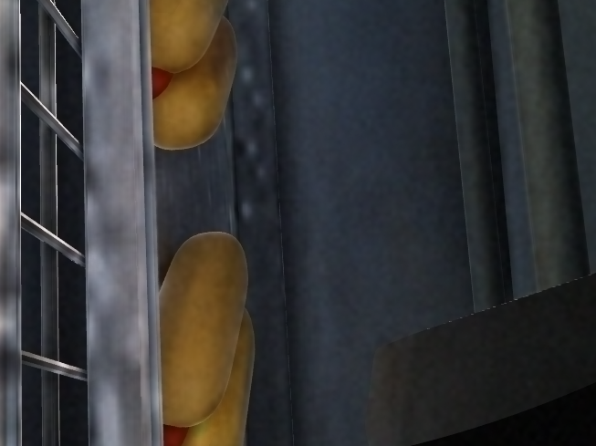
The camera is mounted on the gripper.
### For the point at <534, 270>, what's the left/right correction for the gripper, in meters?
Roughly 0.112 m to the right.

### Project the fingertip-to-point at <534, 270> vector onto the approach axis: how long is it, in meters?
0.170 m in the pointing direction.

### How far across, left or right, is the point at <89, 261> from the jaws, in meters?
About 0.011 m to the left.

### In gripper-forward terms, how far away is the point at <89, 261> from the tips, in meters?
About 0.051 m.

